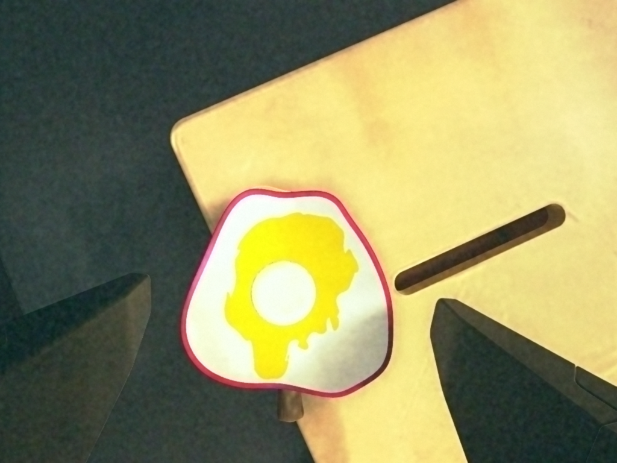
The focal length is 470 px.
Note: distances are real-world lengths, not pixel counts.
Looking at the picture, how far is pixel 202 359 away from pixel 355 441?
61 millimetres

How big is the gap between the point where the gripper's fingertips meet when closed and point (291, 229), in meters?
0.02

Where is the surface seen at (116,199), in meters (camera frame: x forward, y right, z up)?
(0.251, -0.102, 0.017)

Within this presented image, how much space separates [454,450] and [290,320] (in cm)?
7.6

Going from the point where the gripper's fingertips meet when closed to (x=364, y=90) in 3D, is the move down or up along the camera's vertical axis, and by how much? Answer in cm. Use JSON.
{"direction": "up", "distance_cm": 6.2}

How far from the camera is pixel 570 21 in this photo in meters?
0.15

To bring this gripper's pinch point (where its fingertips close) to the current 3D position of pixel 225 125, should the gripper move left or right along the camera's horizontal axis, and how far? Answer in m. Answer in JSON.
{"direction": "left", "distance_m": 0.022}

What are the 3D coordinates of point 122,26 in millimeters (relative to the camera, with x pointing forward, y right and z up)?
(249, -98, 109)

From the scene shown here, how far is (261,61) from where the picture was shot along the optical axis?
0.25 meters

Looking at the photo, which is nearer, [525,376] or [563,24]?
[525,376]

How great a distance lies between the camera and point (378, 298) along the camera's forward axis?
4.74 inches

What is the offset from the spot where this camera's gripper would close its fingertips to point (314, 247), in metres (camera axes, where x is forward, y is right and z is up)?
(0.009, 0.005, 0.014)

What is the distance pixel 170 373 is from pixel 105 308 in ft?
0.61

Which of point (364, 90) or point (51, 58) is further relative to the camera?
point (51, 58)

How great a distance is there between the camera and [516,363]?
3.03 inches

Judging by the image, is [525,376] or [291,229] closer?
[525,376]

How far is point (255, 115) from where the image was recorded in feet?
0.47

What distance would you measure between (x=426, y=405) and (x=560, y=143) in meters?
0.09

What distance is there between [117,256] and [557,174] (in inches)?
8.29

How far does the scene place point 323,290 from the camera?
12.0 centimetres

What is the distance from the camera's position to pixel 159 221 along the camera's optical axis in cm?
25.2

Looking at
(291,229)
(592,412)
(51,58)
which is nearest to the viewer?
(592,412)

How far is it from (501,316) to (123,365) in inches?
4.46

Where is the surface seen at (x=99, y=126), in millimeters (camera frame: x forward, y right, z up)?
(250, -111, 56)

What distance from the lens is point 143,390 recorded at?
254mm

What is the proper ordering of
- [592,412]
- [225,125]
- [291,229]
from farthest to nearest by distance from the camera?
[225,125]
[291,229]
[592,412]

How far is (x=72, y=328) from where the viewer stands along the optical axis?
7.3 cm
